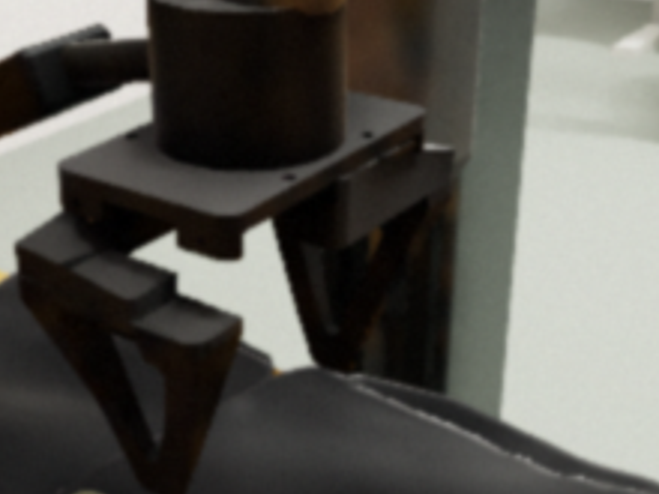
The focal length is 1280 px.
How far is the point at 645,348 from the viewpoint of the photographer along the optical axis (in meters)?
2.26

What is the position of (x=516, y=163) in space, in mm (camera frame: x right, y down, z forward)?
(126, -57, 890)

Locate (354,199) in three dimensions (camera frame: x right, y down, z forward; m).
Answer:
(0.007, -0.014, 0.371)

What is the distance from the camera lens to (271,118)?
1.138 ft

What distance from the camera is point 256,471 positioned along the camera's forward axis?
0.56 m

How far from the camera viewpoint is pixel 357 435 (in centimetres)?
59.4

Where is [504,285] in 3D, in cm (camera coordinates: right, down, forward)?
(12.2, 2.7, 92.6)

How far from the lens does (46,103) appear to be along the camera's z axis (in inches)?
15.55

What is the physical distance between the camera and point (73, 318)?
0.36 meters

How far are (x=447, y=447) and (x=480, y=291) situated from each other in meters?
0.32

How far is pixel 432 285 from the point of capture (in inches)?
33.32

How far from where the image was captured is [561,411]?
206.5 cm

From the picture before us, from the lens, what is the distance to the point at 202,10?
0.34 metres
